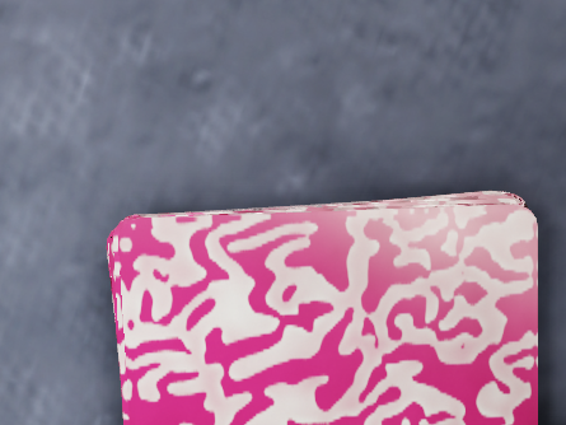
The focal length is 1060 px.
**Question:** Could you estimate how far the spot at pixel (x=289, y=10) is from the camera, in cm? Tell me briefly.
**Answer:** Its depth is about 14.6 centimeters.

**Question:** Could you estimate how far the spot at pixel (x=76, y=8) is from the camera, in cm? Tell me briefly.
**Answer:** Its depth is about 14.7 centimeters.

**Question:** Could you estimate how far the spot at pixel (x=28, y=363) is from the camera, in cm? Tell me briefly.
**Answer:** Its depth is about 15.4 centimeters.

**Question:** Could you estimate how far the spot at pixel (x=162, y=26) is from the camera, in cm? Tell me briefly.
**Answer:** Its depth is about 14.7 centimeters.

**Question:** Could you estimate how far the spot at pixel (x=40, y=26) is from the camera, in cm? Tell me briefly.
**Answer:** Its depth is about 14.7 centimeters.

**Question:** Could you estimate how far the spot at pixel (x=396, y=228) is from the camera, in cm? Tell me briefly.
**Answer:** Its depth is about 14.4 centimeters.

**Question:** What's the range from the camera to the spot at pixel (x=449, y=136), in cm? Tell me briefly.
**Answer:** Around 14.8 centimeters.

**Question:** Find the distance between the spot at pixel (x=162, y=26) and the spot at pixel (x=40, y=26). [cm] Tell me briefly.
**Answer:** About 1.7 centimeters apart.

